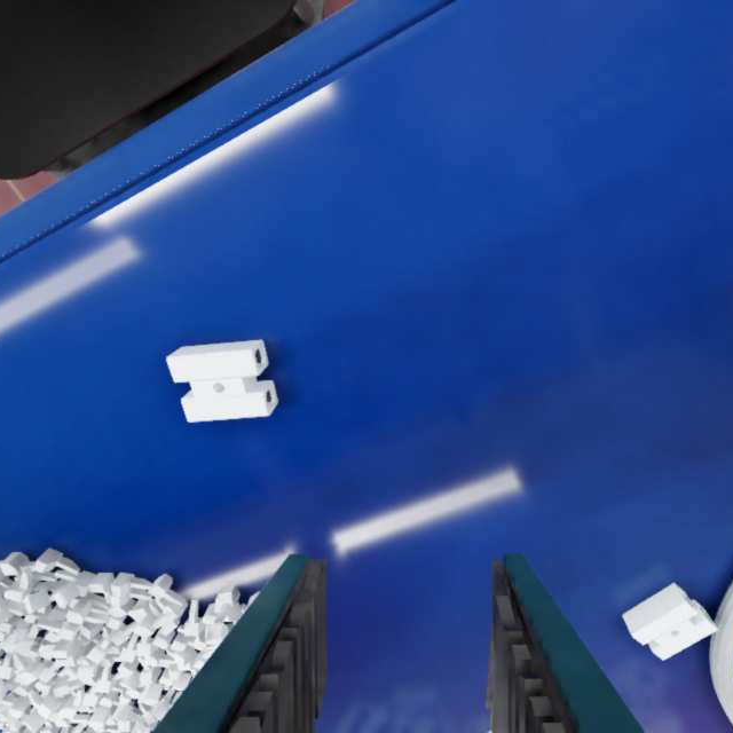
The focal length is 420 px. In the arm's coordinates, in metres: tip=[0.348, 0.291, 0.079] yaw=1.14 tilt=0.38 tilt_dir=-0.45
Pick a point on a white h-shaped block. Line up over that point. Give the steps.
White h-shaped block: pixel (659, 620)
Where the gripper would land: (410, 476)
Error right in the picture ≈ 0.076 m
Error up in the picture ≈ -0.049 m
Picture right, in the arm's axes = (cos(yaw), sin(yaw)) = (cos(1.14), sin(1.14)) = (0.418, 0.909)
Picture up, in the arm's axes = (-sin(yaw), cos(yaw)) = (-0.909, 0.418)
Move = error right * picture right + error up * picture up = 0.076 * (0.418, 0.909) + (-0.049) * (-0.909, 0.418) = (0.076, 0.049) m
Goal = tip + move = (0.348, 0.291) + (0.076, 0.049) = (0.424, 0.340) m
Length of the move = sqrt(0.076^2 + 0.049^2) = 0.090 m
Already lined up (within 0.02 m)? 0.090 >= 0.02, so no
